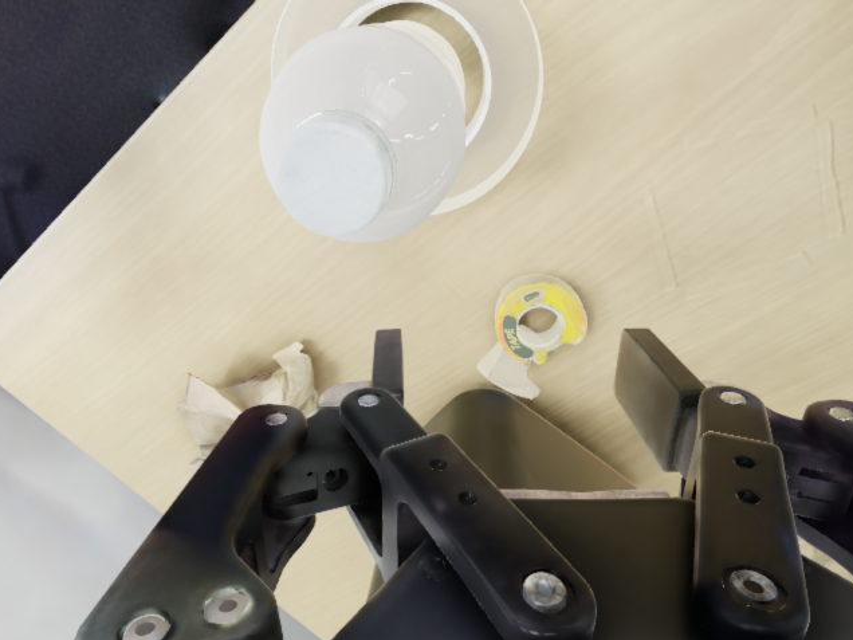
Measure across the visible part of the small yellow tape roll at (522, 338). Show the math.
Real size ≈ 7.6 cm
Opposite edges: (489, 379), (567, 284)
Apparent size = √((567 - 489)² + (379 - 284)²) = 123 px
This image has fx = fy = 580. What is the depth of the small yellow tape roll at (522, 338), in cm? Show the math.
Depth = focal length · real size / apparent size = 580 · 7.6 / 123 = 35.8 cm
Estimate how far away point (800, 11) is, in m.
0.274
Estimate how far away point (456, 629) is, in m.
0.073
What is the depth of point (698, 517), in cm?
8.6
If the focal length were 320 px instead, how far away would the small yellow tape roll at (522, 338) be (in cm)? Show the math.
Depth = focal length · real size / apparent size = 320 · 7.6 / 123 = 19.8 cm
